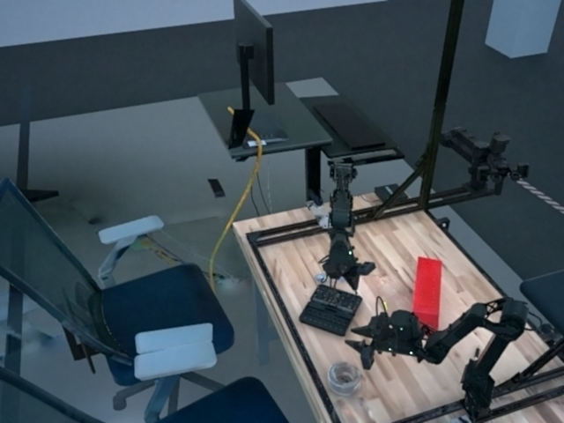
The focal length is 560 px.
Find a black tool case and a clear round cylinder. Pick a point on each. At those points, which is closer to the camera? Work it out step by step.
Black tool case: pixel (337, 321), depth ≈ 183.7 cm
Clear round cylinder: pixel (355, 375), depth ≈ 163.0 cm
Depths: 163.0 < 183.7
Answer: clear round cylinder
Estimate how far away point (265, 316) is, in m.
2.516
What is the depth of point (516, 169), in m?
2.145
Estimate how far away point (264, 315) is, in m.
2.511
